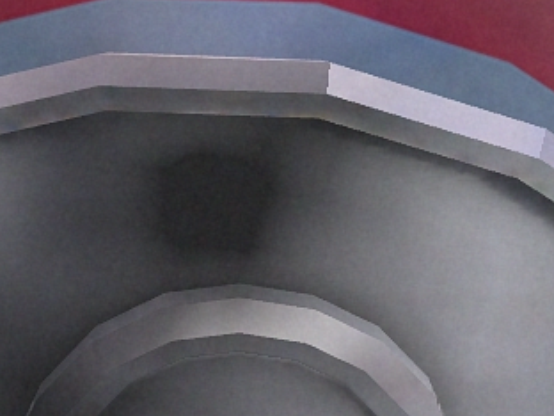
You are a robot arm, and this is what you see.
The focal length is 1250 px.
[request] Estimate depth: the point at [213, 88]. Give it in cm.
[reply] Roughly 3.8 cm.
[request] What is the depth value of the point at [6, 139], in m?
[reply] Roughly 0.043 m.
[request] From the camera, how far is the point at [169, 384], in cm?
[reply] Roughly 4.6 cm.
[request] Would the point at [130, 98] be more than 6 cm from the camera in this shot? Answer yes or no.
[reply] No.
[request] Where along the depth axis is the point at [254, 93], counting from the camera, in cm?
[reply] Roughly 3.9 cm.
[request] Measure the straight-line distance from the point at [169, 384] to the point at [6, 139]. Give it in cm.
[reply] Roughly 1.1 cm.
